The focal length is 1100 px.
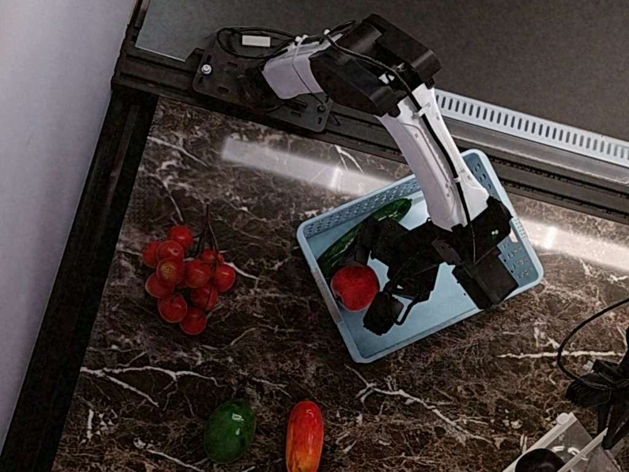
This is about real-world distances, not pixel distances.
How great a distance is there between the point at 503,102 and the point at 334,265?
0.377 meters

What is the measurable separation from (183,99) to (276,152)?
0.511 feet

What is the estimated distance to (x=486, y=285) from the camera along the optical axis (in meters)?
1.355

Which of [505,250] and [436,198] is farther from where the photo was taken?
[505,250]

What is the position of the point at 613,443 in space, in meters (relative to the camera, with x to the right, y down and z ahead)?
(0.393, 0.272, 1.440)

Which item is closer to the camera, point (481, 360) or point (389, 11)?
point (481, 360)

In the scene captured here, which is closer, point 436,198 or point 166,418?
point 436,198

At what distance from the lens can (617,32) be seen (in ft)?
5.626

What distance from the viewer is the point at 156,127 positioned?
159.2 cm

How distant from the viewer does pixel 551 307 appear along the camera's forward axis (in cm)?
160.3

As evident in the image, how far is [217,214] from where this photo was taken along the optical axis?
1.573 m

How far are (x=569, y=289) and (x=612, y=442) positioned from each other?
0.260m

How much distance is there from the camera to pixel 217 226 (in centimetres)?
156.9

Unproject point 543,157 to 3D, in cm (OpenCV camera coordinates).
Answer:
(34.4, -11.9, 165.2)

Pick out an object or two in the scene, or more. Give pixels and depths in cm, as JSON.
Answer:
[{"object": "dark green produce", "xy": [221, 431], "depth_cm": 144.3}, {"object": "red orange mango", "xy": [311, 431], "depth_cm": 147.3}]

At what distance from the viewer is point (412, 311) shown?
157.2 cm

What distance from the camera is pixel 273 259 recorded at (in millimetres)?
1568

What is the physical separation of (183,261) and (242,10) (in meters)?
0.393
